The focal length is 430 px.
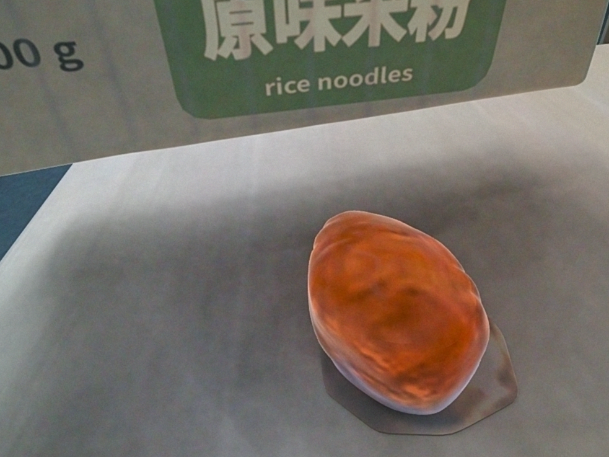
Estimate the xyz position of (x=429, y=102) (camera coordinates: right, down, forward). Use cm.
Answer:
(6.3, -6.3, 21.4)

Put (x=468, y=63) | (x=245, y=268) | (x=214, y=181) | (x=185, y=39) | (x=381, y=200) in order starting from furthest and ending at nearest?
(x=214, y=181) → (x=381, y=200) → (x=245, y=268) → (x=468, y=63) → (x=185, y=39)

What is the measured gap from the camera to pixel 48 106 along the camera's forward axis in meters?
0.182

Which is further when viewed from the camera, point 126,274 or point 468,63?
point 126,274

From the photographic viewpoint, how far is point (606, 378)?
0.550ft

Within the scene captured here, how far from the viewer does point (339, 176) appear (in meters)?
0.302

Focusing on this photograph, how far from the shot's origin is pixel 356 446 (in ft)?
0.511

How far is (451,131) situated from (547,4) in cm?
14.7

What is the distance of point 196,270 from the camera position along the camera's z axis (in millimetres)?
238

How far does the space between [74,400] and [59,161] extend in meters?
0.106

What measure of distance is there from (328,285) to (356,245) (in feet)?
0.059

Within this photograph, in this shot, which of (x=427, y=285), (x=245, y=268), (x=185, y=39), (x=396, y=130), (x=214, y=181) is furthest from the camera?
(x=396, y=130)

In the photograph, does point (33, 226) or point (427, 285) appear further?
point (33, 226)

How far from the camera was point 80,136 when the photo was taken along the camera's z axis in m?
0.193

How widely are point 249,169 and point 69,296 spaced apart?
148 millimetres

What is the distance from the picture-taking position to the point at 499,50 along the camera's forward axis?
0.669ft

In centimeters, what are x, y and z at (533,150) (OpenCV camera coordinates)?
(16.5, -5.6, 30.6)

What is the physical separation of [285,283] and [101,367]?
0.094 meters

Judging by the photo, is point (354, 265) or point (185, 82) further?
point (185, 82)

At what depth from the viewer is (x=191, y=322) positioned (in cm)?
20.9

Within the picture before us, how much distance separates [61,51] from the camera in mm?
170

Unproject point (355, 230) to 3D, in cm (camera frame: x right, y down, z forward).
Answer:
(2.0, 0.1, 16.4)

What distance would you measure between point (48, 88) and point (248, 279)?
125 millimetres
